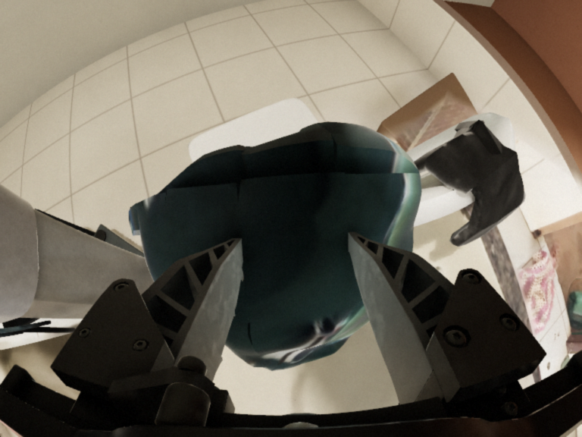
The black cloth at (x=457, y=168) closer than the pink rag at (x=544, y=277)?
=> yep
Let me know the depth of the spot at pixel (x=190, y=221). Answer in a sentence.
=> The camera's distance to the spot at pixel (x=190, y=221) comes out to 11.8 cm.
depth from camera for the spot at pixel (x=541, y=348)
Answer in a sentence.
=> The depth of the spot at pixel (x=541, y=348) is 3.3 cm.
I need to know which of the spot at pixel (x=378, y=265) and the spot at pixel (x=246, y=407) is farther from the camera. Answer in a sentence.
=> Seen from the camera, of the spot at pixel (x=378, y=265) and the spot at pixel (x=246, y=407) the further one is the spot at pixel (x=246, y=407).
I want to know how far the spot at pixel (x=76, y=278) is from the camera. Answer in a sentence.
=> Looking through the camera, the spot at pixel (x=76, y=278) is about 24.8 cm away.
